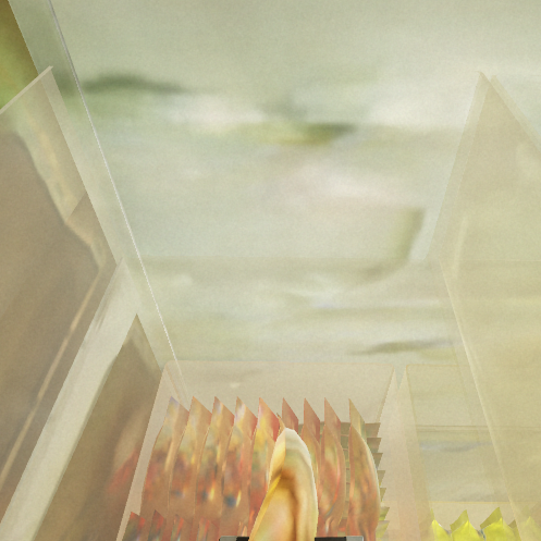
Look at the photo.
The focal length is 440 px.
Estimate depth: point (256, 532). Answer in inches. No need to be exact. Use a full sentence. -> Point (256, 532) has a depth from the camera of 5 inches.
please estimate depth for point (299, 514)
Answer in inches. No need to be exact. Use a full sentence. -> In this image, the depth of point (299, 514) is roughly 5 inches.
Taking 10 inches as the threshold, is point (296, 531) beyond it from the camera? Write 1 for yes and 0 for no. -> 0
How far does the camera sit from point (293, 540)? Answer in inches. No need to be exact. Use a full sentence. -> The camera sees point (293, 540) at a depth of 5 inches.
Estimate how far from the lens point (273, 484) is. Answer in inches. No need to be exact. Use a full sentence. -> The range from the camera to point (273, 484) is 5 inches.
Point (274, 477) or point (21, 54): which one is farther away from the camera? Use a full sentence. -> Between point (274, 477) and point (21, 54), the more distant from the lens is point (21, 54).
